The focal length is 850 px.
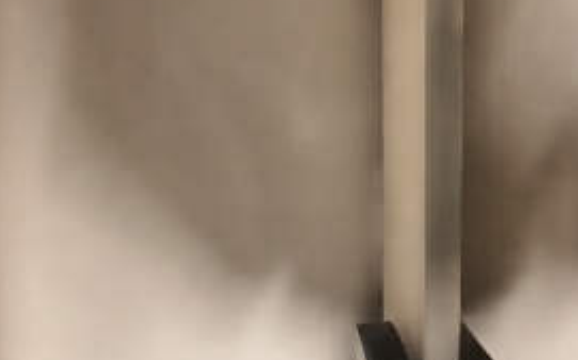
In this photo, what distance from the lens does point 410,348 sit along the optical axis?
153 mm

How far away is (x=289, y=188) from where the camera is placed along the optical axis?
16.4cm

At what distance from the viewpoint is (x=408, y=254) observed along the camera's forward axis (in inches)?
5.93

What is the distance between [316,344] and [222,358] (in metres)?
0.019

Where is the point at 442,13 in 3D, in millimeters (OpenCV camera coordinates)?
(24, -26, 132)

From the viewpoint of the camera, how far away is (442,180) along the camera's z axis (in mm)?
138

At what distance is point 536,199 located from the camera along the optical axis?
0.167 m

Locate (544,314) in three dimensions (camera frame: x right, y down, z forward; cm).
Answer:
(5.1, 2.7, 17.2)

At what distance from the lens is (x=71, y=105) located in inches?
6.21

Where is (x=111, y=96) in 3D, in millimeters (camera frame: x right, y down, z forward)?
(-34, -16, 158)

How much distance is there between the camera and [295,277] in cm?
16.8

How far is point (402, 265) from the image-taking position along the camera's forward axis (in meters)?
0.155

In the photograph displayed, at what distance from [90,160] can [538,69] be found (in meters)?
0.087

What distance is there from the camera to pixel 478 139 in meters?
0.164
